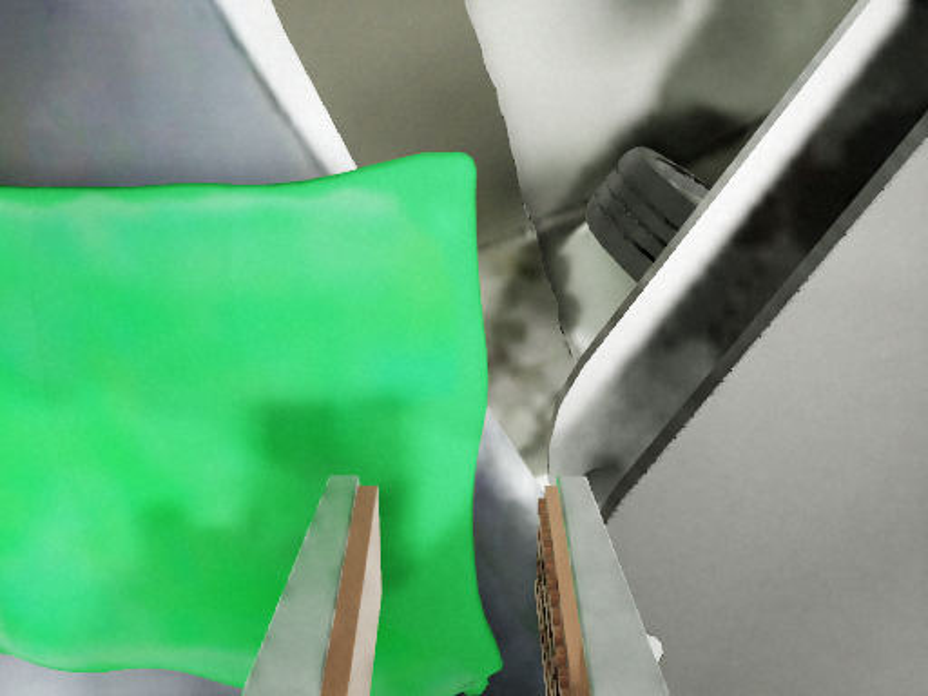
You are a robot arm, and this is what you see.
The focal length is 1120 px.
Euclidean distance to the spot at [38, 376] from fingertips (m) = 0.08
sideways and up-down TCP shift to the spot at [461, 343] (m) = 0.00 to the right and 0.02 up
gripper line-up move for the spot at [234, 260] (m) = 0.04 to the left and 0.04 up
